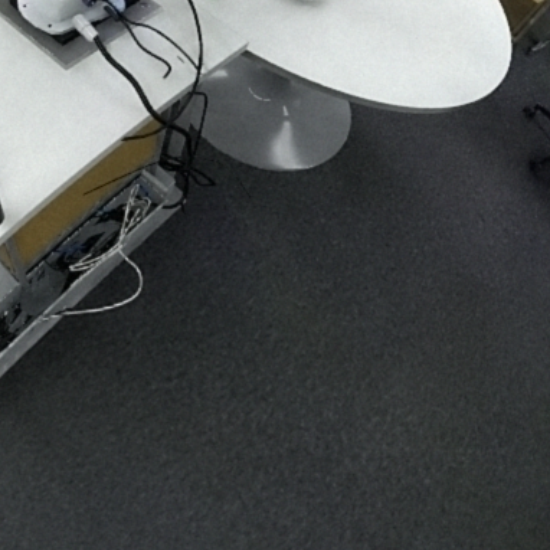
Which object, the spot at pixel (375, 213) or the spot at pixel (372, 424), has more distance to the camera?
The spot at pixel (375, 213).

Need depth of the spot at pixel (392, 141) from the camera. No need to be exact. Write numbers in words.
Two hundred five centimetres.

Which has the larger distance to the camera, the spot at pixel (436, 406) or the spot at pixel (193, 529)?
The spot at pixel (436, 406).

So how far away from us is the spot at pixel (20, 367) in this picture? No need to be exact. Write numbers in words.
One hundred thirty-two centimetres.

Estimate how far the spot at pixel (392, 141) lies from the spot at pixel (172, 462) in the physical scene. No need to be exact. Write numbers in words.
One hundred forty-eight centimetres.

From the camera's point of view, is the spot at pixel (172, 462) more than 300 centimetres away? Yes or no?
No.

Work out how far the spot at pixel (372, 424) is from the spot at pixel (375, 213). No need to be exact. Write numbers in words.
Seventy-six centimetres.

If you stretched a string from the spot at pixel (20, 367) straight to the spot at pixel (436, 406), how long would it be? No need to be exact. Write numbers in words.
One hundred thirty-five centimetres.

